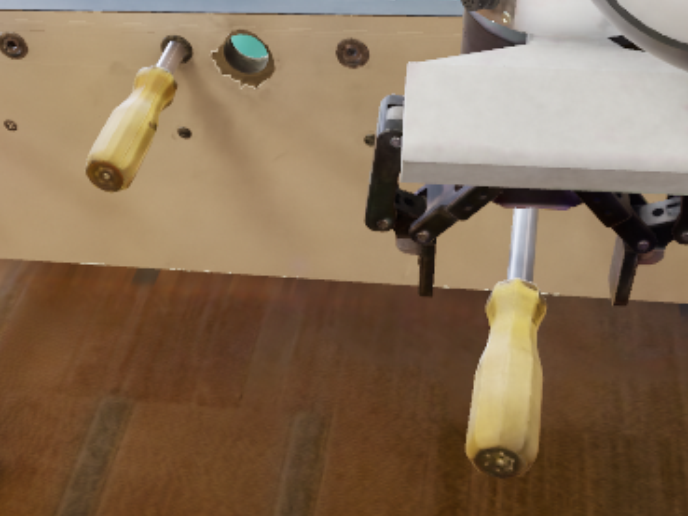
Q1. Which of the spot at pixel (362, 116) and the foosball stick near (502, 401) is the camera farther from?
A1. The spot at pixel (362, 116).

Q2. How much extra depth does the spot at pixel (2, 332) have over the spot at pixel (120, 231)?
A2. 79.0 cm.

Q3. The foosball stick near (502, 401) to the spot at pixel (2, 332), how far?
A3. 144.6 cm.

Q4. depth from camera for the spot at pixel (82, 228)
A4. 106.8 cm.

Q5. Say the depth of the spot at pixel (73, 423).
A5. 168.7 cm.

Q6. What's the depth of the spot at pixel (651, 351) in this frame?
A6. 170.0 cm.

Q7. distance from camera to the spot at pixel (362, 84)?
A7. 89.3 cm.

